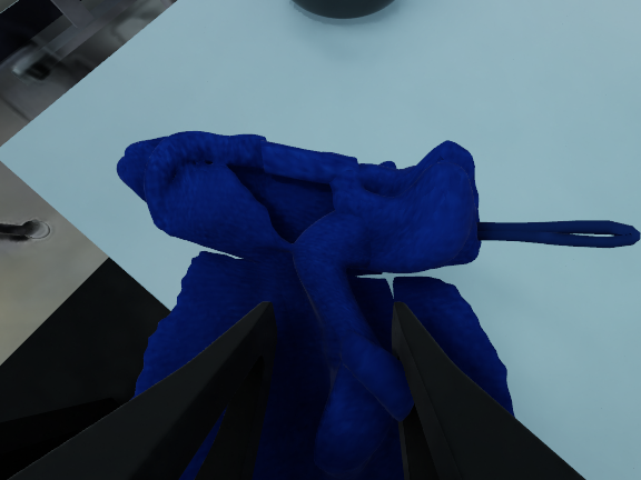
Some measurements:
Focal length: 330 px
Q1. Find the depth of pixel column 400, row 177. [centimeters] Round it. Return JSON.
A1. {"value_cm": 10}

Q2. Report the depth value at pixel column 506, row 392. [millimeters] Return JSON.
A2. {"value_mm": 91}

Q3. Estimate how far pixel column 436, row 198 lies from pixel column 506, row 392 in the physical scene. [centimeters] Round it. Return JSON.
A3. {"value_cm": 6}

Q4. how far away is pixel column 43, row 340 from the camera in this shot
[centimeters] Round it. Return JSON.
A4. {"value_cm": 77}

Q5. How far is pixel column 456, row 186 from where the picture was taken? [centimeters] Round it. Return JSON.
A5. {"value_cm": 9}

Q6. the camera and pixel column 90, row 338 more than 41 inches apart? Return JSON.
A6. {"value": false}

